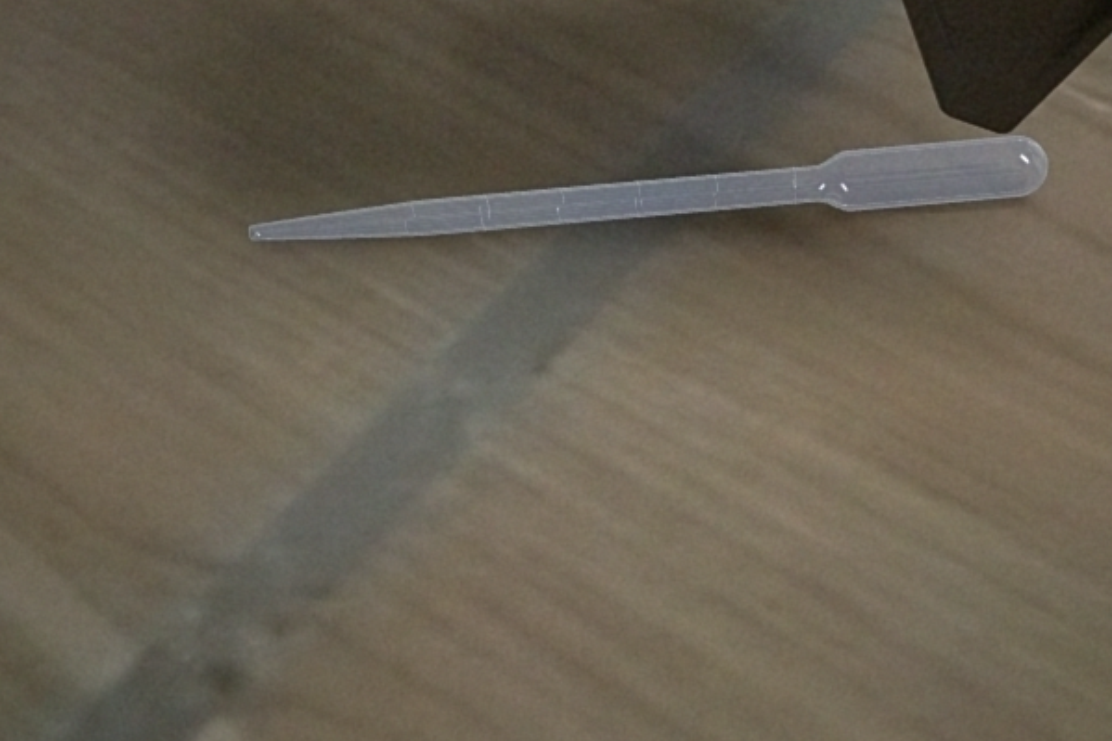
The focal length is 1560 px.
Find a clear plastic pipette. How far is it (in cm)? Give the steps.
Location: (1007, 168)
Edge pixels: (248, 232), (1046, 163)
Size in the image = sqrt((1046 - 248)^2 + (232 - 163)^2) = 801 px
True size: about 15.4 cm
Distance from the camera = focal length * true size / size in the image = 1560 * 15.4 / 801 = 30.0 cm
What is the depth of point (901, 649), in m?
0.233
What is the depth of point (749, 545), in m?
0.249
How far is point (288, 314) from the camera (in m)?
0.296
